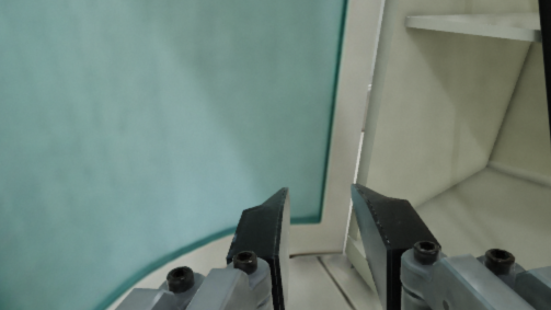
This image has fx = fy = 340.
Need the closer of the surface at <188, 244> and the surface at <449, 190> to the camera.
The surface at <188, 244>
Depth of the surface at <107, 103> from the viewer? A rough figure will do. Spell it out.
Twenty-four centimetres
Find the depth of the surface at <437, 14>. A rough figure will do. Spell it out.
Thirty-two centimetres
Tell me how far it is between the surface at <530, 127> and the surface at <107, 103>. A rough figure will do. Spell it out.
Fifty-seven centimetres
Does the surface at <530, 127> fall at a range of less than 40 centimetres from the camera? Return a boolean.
False
